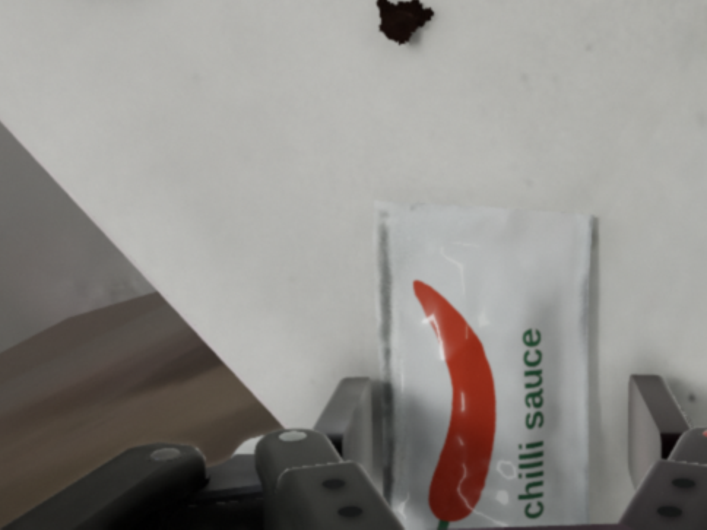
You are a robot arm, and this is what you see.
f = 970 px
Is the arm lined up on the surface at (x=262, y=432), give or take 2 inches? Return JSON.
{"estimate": false}
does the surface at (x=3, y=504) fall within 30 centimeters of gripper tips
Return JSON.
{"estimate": true}
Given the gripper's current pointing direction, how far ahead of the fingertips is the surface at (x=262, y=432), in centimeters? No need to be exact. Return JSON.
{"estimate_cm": 13}
